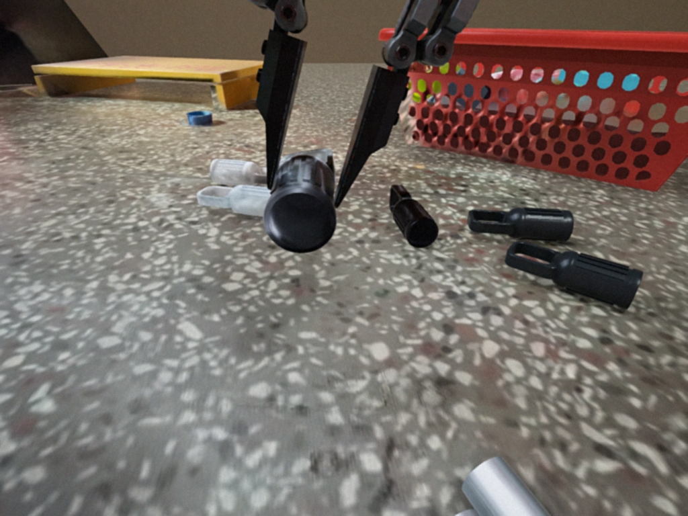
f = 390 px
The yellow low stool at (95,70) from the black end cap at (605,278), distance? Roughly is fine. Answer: 100 centimetres
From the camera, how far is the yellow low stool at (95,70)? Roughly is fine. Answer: 83 centimetres
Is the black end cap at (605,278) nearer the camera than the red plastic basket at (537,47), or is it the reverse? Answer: The black end cap
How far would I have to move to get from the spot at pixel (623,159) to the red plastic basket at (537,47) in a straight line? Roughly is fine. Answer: 16 centimetres
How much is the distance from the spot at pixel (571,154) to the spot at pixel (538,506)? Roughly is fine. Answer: 45 centimetres
